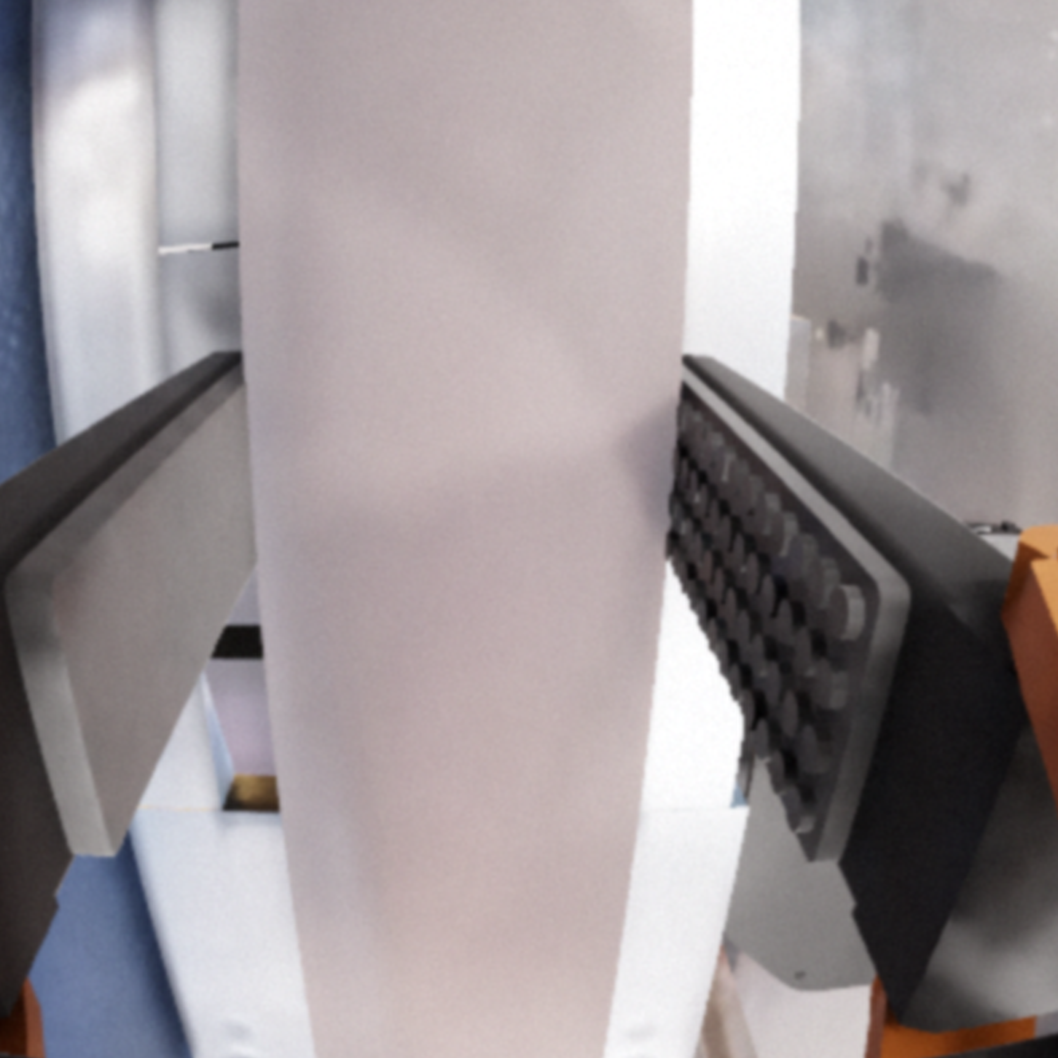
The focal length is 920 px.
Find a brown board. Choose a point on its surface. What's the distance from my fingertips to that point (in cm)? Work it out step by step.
Where the fingertips would meet: pixel (461, 435), depth ≈ 10.9 cm
Brown board: pixel (500, 264), depth ≈ 8.7 cm
Ahead = object depth − fingertip depth = 8.7 − 10.9 = -2.2 cm
Right of the fingertips ≈ 0.4 cm
Down from the fingertips ≈ -1.3 cm
Distance = √(ahead² + right² + down²) = √((-2.2)² + 0.4² + (-1.3)²) = 2.6 cm
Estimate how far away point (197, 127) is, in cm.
12.1
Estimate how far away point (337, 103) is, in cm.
8.0
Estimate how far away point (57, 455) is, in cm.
6.5
